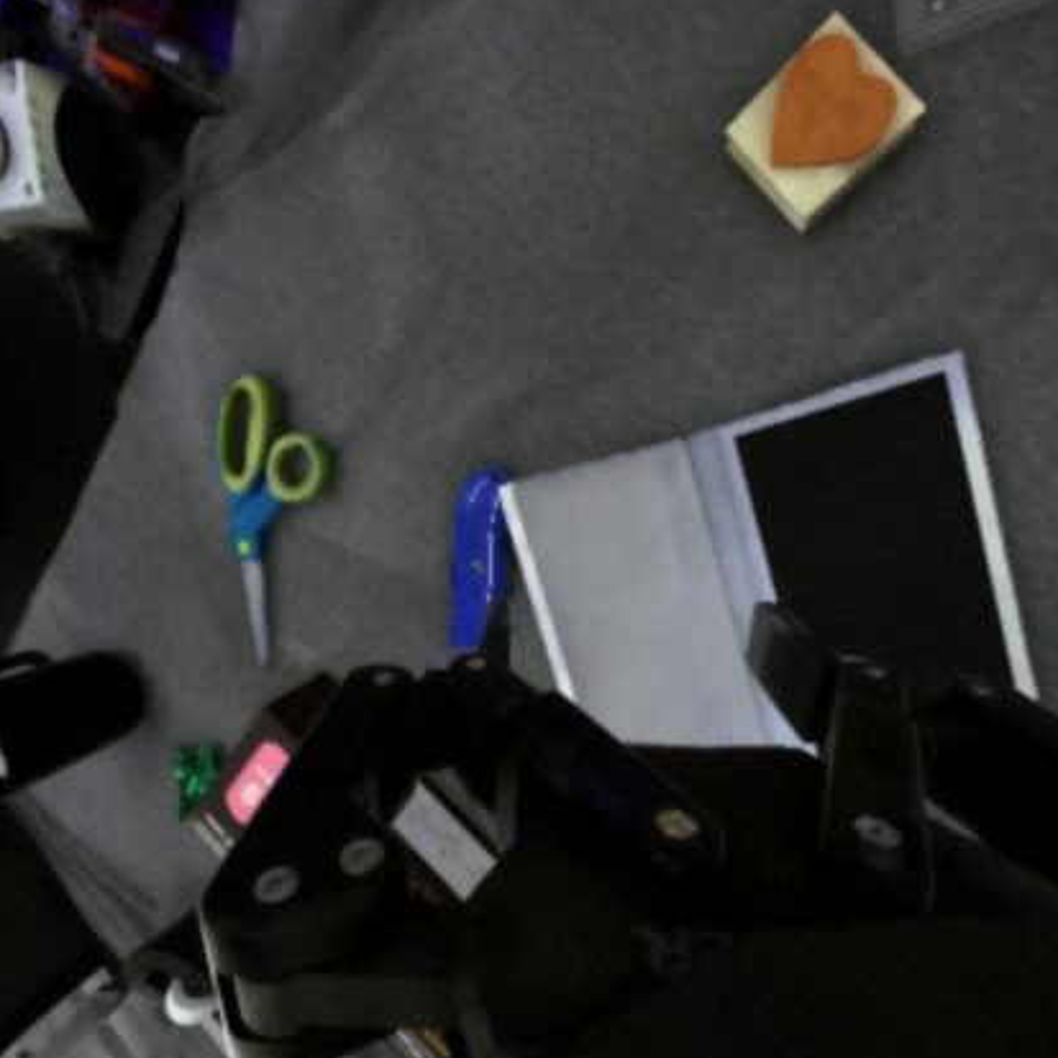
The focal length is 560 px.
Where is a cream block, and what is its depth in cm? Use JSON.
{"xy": [831, 134], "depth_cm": 21.8}
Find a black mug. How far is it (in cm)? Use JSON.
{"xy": [47, 708], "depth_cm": 39.7}
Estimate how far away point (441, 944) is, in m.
0.067
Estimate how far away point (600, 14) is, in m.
0.256
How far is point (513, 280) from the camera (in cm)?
29.4
